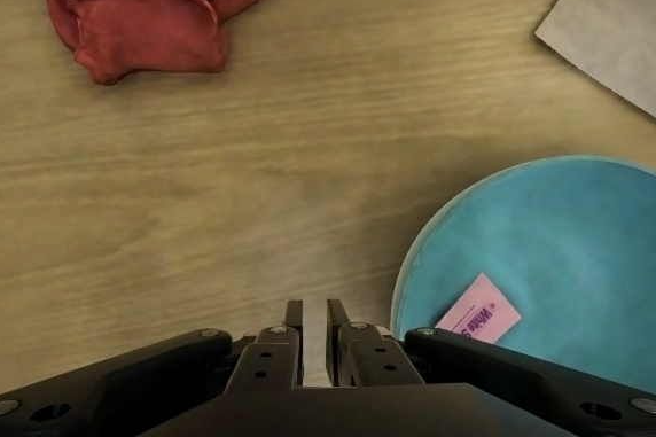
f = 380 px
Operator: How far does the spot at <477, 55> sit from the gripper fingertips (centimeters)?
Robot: The spot at <477, 55> sits 19.8 centimeters from the gripper's fingertips.
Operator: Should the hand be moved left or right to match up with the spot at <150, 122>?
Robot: With the gripper as reference, the spot at <150, 122> sits to the left.
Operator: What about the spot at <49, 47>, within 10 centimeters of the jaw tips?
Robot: No
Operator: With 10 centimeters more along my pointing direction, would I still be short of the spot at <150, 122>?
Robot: No
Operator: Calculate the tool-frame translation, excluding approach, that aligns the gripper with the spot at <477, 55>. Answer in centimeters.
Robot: In the tool frame, pointing the fingers straight at the spot at <477, 55> calls for a shift of 10.4 centimeters right and 14.5 centimeters up.
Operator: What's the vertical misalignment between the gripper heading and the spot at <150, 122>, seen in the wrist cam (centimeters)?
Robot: The TCP, moving up or down in the tool frame to center on the spot at <150, 122>, needs to go 10.3 centimeters up.
